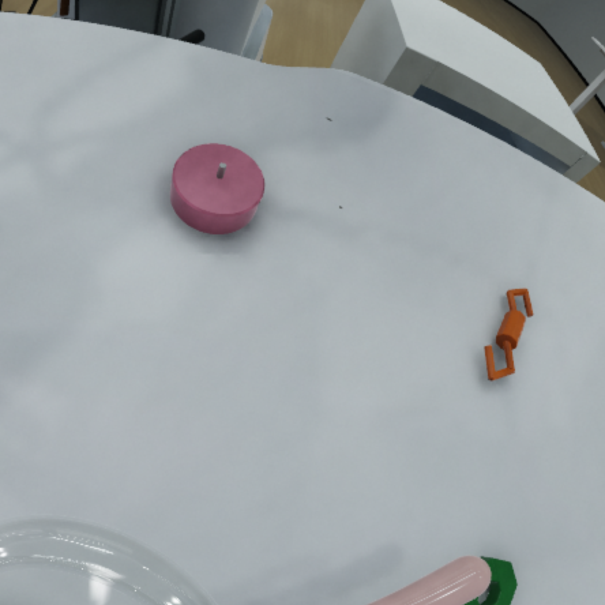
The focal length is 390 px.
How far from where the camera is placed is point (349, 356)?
145 mm

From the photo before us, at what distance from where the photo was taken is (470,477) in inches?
5.59

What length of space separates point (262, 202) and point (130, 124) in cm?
7.1

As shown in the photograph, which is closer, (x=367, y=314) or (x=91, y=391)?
(x=91, y=391)

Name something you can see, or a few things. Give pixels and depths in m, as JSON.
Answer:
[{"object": "orange hooked cylinder", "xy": [508, 344], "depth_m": 0.167}, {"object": "candle", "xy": [199, 198], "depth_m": 0.131}, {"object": "pink spoon", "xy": [466, 585], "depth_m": 0.071}]

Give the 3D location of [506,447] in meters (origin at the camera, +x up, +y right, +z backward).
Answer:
(-0.069, 0.091, -0.154)

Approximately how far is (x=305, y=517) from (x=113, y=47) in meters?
0.238

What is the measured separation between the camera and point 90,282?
0.120m

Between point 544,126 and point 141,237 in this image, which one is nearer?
point 141,237

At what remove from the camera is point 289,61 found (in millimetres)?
1418

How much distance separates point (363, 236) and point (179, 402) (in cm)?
10.4

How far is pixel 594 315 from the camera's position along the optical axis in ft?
0.725

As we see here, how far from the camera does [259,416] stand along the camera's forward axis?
125mm

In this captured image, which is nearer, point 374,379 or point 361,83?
point 374,379

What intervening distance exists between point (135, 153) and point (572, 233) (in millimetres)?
303

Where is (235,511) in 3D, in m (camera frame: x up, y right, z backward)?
(-0.066, -0.021, -0.110)

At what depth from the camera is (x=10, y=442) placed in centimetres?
9.2

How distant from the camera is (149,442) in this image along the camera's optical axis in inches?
4.30
